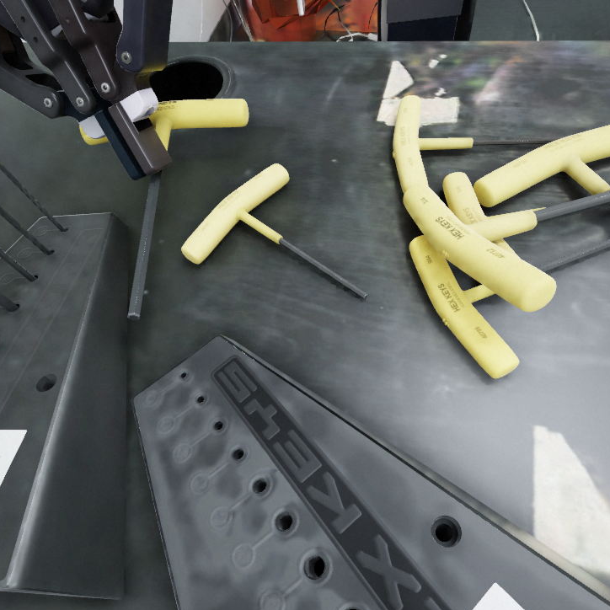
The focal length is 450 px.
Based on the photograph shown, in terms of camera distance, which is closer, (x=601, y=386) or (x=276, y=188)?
(x=601, y=386)

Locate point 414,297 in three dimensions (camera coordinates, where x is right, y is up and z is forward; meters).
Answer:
(0.054, 0.004, 0.227)

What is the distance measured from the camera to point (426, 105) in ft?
0.98

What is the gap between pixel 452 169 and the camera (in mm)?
267

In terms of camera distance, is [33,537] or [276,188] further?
[276,188]

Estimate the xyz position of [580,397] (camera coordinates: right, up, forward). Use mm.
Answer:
(116, -39, 192)

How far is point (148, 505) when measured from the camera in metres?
0.19

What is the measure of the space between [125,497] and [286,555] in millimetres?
86

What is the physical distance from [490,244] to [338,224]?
0.304 feet

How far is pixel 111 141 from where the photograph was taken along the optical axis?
24.1 centimetres

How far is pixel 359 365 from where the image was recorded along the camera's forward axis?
21.3 cm

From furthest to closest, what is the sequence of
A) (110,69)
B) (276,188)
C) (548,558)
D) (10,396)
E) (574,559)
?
(276,188)
(110,69)
(10,396)
(574,559)
(548,558)

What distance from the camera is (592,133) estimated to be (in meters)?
0.24

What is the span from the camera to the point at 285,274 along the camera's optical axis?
0.24 m

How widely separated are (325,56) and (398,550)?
1.086 feet

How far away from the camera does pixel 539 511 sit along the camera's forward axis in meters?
0.17

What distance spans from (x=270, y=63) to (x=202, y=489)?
12.21 inches
